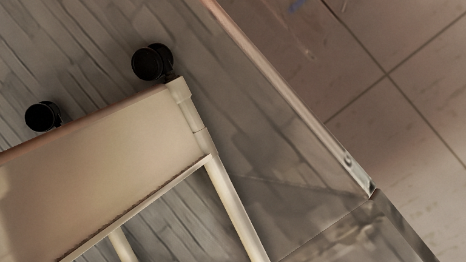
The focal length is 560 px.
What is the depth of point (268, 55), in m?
0.98
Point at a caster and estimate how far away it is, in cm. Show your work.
Pixel: (45, 118)
Edge pixels: (26, 123), (60, 110)
Apparent span = √((60 − 26)² + (123 − 110)²) = 36 px
Actual span ≈ 3.7 cm
Distance from the camera = focal length × actual span ÷ apparent span = 560 × 3.7 ÷ 36 = 57.6 cm
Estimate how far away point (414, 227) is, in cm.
95.4
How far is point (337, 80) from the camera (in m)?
0.93
